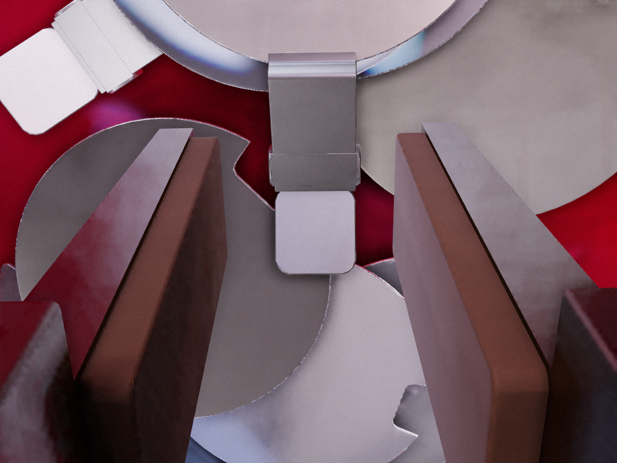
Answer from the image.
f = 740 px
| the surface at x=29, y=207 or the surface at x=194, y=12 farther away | the surface at x=29, y=207 |
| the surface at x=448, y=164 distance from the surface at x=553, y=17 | 2.2 inches |
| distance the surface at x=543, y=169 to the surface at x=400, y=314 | 1.4 inches |
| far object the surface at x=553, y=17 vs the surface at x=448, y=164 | the surface at x=553, y=17 |
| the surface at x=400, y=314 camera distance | 5.3 inches |
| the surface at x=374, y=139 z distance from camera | 4.9 inches |
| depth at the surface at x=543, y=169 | 4.9 inches |
